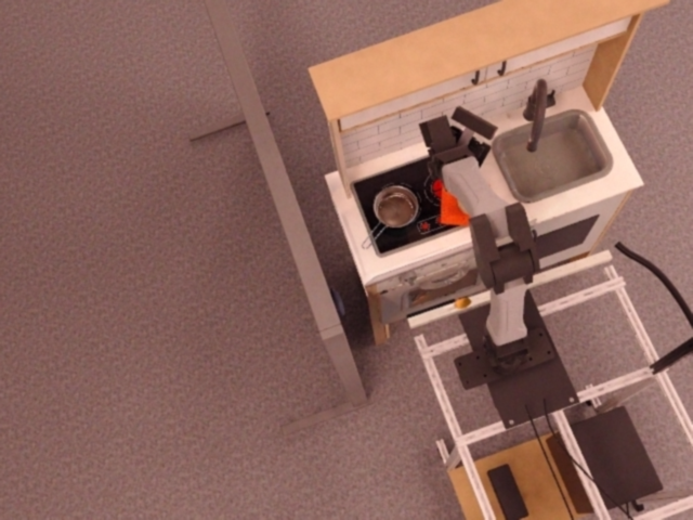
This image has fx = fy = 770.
> Find the depth of the point at (x=539, y=233). Answer in m.
1.82 m
> depth from camera for the point at (x=161, y=165)
Answer in m.
2.55 m
> Along the viewing direction, how far away is the silver pot @ (x=393, y=212) in m?
1.73 m
> From where this photo was taken, how far away is the point at (x=441, y=477) in m?
2.16 m
> depth from camera for the point at (x=538, y=351)
Answer in m.
1.60 m
